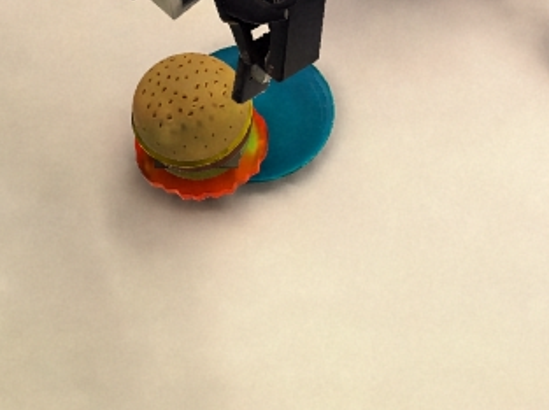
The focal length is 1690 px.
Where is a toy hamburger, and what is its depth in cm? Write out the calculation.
Pixel: (181, 155)
Endpoints: (189, 52), (209, 196)
Size in the image = sqrt((209 - 189)^2 + (196 - 52)^2) = 145 px
Real size: about 8.4 cm
Depth = focal length * real size / size in the image = 1690 * 8.4 / 145 = 97.9 cm
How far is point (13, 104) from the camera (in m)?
1.049
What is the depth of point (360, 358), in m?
0.931
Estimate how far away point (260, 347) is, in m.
0.942
